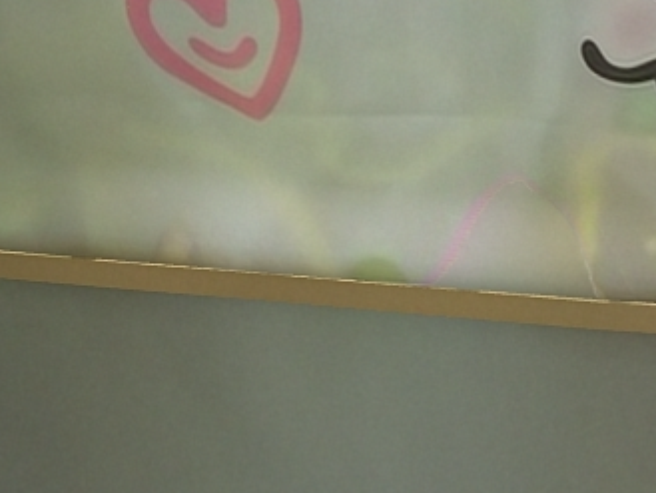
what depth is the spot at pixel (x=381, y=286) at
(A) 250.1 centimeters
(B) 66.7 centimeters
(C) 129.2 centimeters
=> (B) 66.7 centimeters
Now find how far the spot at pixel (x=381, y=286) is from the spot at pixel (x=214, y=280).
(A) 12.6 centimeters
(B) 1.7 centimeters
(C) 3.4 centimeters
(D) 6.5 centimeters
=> (A) 12.6 centimeters
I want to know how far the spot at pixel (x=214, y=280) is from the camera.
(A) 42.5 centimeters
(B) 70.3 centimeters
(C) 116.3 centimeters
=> (B) 70.3 centimeters
